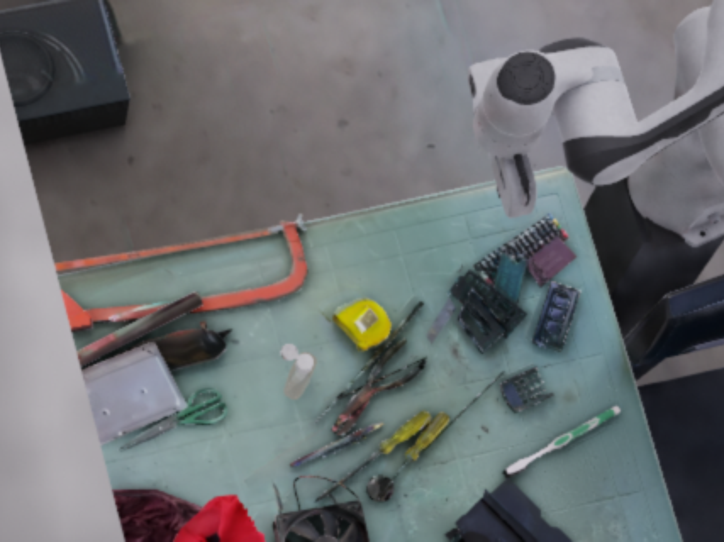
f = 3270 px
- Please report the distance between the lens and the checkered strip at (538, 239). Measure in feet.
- About 15.0 feet.
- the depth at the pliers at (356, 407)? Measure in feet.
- About 14.6 feet.
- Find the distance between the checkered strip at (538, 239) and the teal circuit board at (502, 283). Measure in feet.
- About 0.3 feet.
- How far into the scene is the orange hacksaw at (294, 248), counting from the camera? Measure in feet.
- About 14.8 feet.
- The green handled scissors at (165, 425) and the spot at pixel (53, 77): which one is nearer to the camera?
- The green handled scissors at (165, 425).
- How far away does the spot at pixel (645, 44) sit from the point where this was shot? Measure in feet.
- About 18.1 feet.
